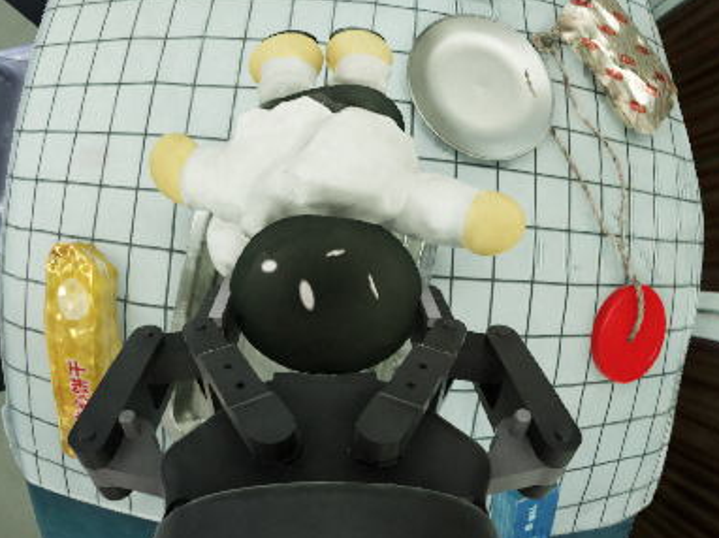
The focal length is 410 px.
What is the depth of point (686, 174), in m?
0.304
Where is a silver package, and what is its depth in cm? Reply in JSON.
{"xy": [635, 61], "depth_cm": 27.7}
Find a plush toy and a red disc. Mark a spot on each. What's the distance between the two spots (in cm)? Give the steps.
Plush toy: at (288, 232), depth: about 14.8 cm
Red disc: at (616, 333), depth: about 28.0 cm
Difference in the image plane: about 28.7 cm
Depth difference = 28.0 - 14.8 = 13.2 cm
Distance = sqrt(difference in the image plane^2 + depth difference^2) = sqrt(28.7^2 + 13.2^2) = 31.6 cm
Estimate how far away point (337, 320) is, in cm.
13.4
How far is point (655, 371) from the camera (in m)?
0.289
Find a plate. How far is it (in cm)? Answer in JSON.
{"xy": [482, 70], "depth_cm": 31.3}
